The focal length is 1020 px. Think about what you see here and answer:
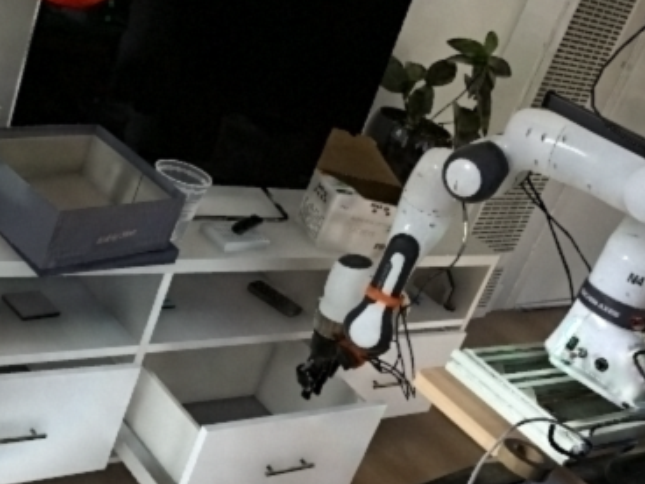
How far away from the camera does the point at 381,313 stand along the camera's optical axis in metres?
1.972

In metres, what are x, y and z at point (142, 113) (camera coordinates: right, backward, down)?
(-0.367, -2.071, -0.263)

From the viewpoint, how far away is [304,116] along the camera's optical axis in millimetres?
2382

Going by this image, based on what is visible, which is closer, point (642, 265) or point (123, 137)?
point (642, 265)

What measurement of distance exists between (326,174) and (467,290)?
2.160 feet

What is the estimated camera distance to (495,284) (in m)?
3.651

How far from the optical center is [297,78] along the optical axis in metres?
2.308

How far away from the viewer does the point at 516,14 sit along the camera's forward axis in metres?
3.126

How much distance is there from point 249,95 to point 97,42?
0.420 meters

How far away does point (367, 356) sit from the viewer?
2.078m

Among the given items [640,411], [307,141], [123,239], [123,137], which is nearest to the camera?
[640,411]

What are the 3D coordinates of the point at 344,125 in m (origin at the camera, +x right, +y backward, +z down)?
(0.053, -2.488, -0.284)

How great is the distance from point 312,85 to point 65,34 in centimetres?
66.2

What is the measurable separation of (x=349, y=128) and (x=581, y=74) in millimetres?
1118

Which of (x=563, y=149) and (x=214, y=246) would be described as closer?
(x=563, y=149)

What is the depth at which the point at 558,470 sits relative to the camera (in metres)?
1.521

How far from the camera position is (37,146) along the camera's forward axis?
189.7 centimetres
